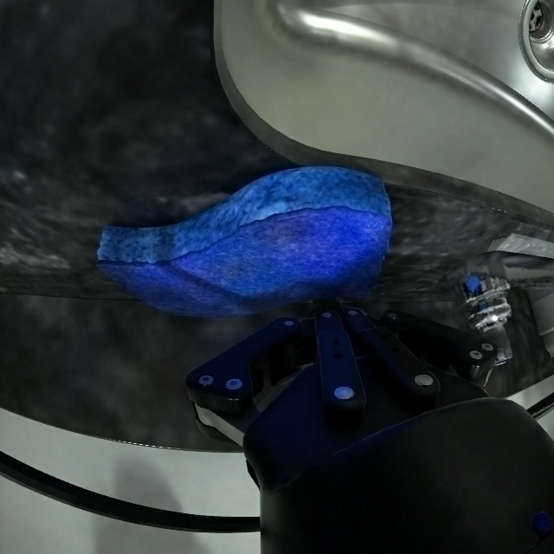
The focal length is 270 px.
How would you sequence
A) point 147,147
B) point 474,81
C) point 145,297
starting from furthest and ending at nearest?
point 474,81 → point 145,297 → point 147,147

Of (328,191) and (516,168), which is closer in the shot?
(328,191)

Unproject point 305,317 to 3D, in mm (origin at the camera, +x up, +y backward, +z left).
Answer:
(-20, -135, -14)

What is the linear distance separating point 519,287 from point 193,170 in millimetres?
187

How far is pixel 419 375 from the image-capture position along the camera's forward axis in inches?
2.89

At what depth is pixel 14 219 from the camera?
3.28 inches

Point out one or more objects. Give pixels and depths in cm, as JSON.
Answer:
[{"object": "blue cleaning cloth", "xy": [245, 267], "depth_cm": 9.3}]

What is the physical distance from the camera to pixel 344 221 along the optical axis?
0.073m

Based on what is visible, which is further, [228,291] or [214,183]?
[228,291]

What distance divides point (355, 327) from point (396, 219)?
0.160 ft

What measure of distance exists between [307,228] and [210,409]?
65 millimetres

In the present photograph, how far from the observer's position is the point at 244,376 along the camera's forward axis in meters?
0.085

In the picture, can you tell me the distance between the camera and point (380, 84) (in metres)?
0.129

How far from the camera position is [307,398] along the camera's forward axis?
0.254ft

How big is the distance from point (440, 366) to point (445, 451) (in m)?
0.096

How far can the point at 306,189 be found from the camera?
0.242 feet

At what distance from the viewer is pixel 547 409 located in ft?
0.220

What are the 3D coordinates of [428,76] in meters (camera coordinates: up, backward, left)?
(0.151, -0.144, -0.114)
